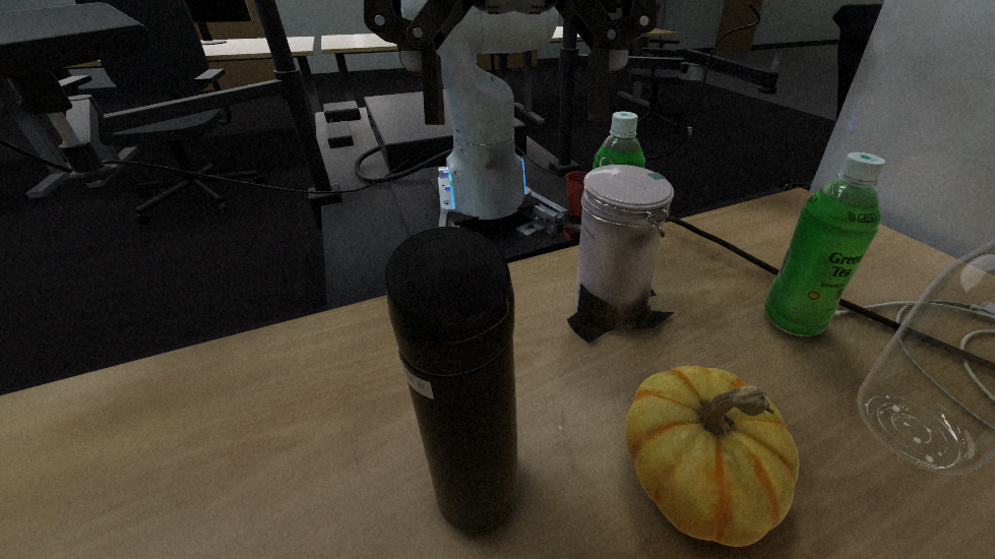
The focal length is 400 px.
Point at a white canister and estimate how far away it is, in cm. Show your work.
Location: (627, 247)
Edge pixels: (578, 255), (654, 273)
Span in pixels = sqrt((654 - 578)^2 + (273 - 255)^2) = 78 px
Real span: about 8.5 cm
Depth = focal length * real span / span in pixels = 400 * 8.5 / 78 = 43.6 cm
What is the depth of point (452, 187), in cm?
73.9
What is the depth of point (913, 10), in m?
0.60
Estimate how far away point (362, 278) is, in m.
0.68
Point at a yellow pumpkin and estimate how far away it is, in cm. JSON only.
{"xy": [735, 493], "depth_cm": 26.1}
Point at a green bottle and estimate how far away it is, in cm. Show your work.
Location: (810, 277)
Edge pixels: (784, 331), (860, 179)
Span in pixels = sqrt((860 - 784)^2 + (331 - 179)^2) = 170 px
Real span: about 18.3 cm
Depth = focal length * real span / span in pixels = 400 * 18.3 / 170 = 43.1 cm
